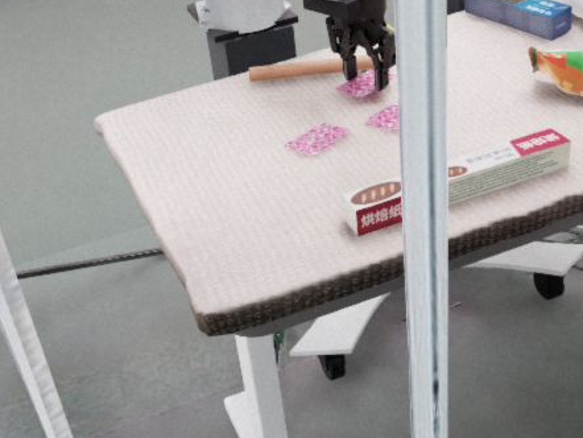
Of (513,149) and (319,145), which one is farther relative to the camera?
(319,145)

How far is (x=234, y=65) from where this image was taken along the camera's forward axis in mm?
1663

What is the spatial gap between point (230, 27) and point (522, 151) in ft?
2.36

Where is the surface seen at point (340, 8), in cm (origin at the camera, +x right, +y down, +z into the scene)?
(7.1, -30.0, 123.6)

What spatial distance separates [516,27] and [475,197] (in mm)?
539

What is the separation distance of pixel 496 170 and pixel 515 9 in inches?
20.36

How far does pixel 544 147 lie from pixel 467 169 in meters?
0.11

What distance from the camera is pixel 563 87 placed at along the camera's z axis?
129.4 centimetres

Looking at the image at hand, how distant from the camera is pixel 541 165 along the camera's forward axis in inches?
44.67

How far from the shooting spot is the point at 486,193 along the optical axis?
3.683 ft

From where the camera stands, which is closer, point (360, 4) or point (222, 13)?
point (360, 4)

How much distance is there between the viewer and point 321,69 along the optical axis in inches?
57.16

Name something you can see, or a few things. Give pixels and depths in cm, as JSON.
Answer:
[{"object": "blue cookie box", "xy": [520, 9], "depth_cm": 149.9}, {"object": "light brown rod", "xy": [290, 70], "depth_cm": 145.3}, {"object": "playing card", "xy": [367, 81], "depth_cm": 139.6}]

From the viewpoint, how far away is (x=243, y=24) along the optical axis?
1636 mm

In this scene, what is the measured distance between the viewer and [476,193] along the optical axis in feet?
3.66

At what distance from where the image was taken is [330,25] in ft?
4.49

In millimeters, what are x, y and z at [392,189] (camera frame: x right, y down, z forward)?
(125, -37, 1084)

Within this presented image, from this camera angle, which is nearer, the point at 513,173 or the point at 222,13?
the point at 513,173
